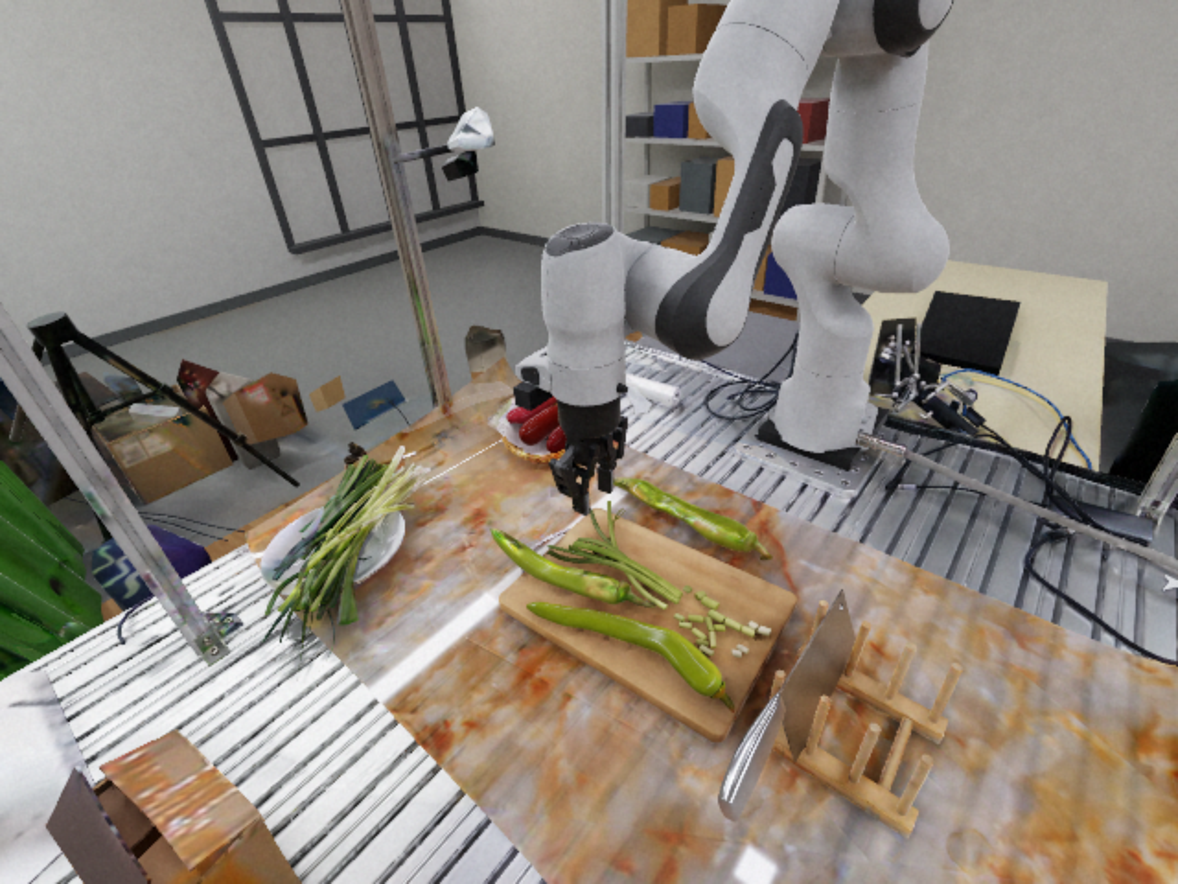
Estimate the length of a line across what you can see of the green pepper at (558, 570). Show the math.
True size: about 23.1 cm
Edges: (498, 546), (646, 607)
Apparent size = sqrt((646 - 498)^2 + (607 - 546)^2) = 160 px
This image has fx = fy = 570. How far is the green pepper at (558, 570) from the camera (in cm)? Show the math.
Depth = focal length * true size / apparent size = 570 * 23.1 / 160 = 82.3 cm
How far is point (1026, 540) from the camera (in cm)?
85.1
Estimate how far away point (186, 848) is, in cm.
45.3
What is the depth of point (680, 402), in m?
1.238
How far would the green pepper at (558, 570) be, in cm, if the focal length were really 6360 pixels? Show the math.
Depth = focal length * true size / apparent size = 6360 * 23.1 / 160 = 918.2 cm
